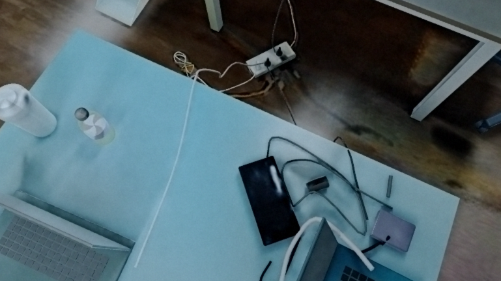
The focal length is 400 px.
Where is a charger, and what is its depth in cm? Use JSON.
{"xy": [405, 231], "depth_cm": 98.4}
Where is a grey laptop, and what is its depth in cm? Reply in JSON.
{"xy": [66, 266], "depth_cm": 98.6}
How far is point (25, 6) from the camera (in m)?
2.275
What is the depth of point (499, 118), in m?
1.811
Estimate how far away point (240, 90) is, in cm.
203.0
